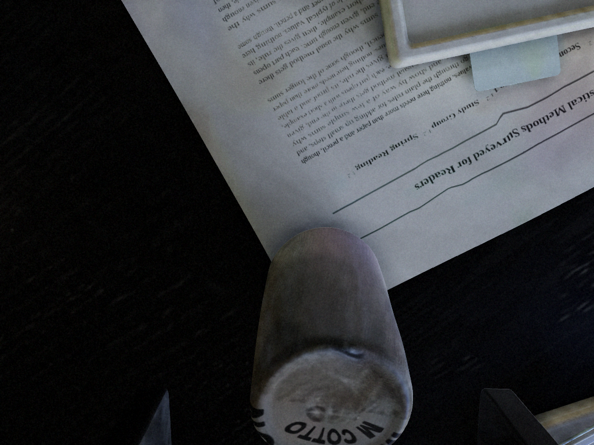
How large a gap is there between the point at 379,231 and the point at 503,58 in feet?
0.289

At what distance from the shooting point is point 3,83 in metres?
0.211

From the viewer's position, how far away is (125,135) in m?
0.214

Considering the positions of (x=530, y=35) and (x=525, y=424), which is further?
(x=530, y=35)

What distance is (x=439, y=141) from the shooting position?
211mm

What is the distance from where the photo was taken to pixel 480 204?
21.4cm

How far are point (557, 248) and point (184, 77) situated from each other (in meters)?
0.181

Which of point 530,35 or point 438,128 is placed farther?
point 438,128

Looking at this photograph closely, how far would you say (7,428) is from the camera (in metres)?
0.236

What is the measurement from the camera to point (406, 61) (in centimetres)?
18.9

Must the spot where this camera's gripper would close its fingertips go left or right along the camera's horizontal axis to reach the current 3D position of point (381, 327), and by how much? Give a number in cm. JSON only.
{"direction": "right", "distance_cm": 1.9}

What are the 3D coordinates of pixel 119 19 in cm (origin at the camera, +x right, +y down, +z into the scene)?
(-7.5, -8.6, 20.7)

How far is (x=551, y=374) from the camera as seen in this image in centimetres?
23.0

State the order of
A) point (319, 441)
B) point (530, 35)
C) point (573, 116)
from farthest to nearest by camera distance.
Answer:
point (573, 116)
point (530, 35)
point (319, 441)

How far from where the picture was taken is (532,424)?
10.2 centimetres

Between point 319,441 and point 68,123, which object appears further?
point 68,123

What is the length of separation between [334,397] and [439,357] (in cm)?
10.3

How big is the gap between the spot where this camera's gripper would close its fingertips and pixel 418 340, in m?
0.110

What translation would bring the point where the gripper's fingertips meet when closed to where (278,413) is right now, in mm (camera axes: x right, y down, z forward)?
(-12, 8, 15)

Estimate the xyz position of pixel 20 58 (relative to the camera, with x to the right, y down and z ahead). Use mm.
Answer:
(-118, -70, 209)

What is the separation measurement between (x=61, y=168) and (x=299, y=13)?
0.405 feet

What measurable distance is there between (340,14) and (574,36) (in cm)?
9.7

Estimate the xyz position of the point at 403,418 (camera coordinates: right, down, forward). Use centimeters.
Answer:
(3.1, 5.8, 14.4)

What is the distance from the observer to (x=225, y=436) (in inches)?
9.29

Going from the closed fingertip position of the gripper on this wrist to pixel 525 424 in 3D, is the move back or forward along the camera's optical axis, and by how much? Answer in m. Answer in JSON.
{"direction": "back", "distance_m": 0.028}

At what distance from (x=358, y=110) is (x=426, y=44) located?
0.039 meters

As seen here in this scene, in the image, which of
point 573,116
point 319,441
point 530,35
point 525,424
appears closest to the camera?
point 525,424
